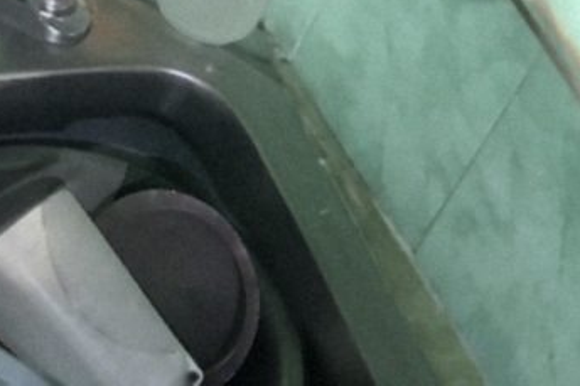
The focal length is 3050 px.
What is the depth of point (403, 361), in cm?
222.9
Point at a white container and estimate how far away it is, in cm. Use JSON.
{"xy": [112, 326], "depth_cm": 221.5}
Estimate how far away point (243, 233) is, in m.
2.33
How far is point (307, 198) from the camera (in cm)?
230.6
